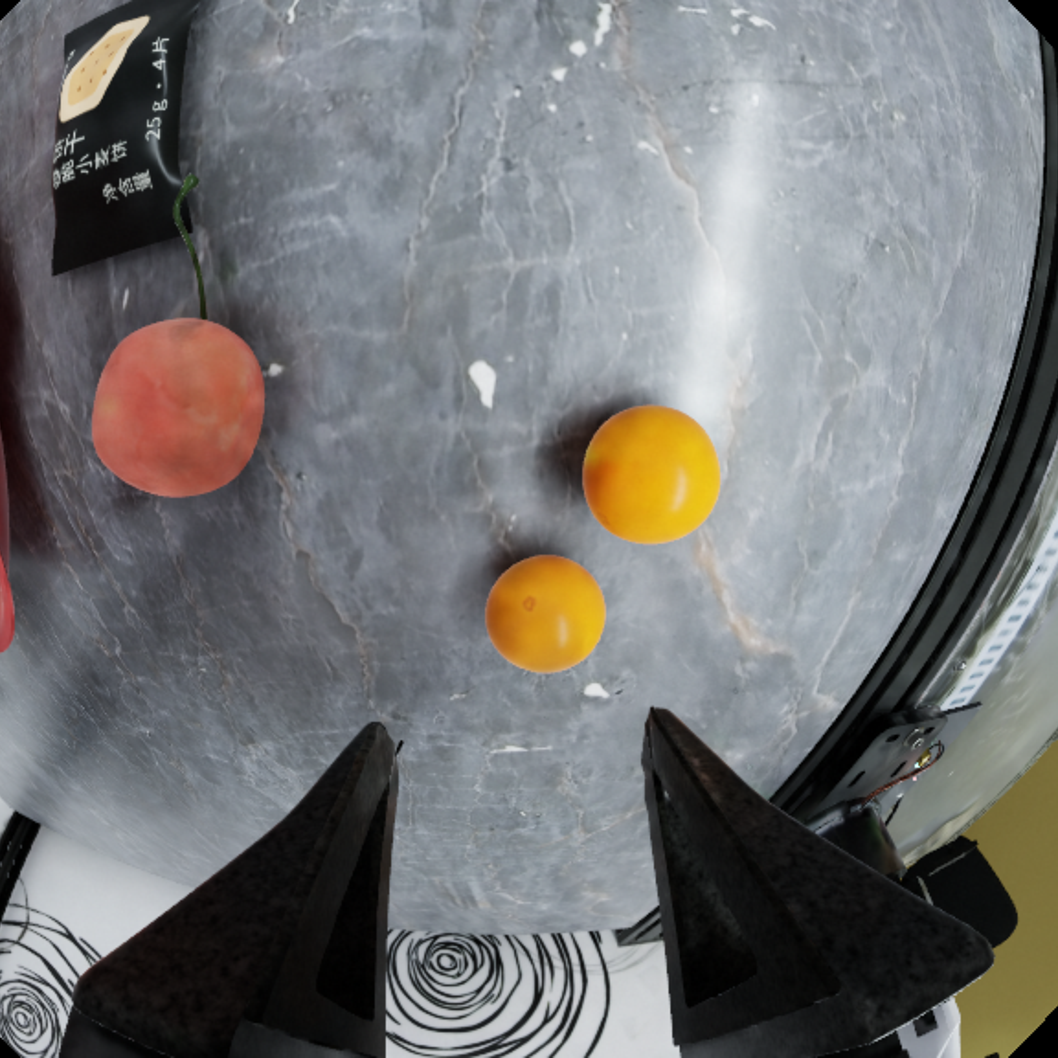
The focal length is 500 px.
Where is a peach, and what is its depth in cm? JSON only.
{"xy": [201, 397], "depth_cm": 8.2}
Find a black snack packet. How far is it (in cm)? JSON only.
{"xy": [94, 208], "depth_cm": 7.7}
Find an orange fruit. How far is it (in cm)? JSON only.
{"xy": [638, 496], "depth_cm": 10.2}
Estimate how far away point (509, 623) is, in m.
0.120
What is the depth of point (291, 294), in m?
0.104
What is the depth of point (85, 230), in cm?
8.1
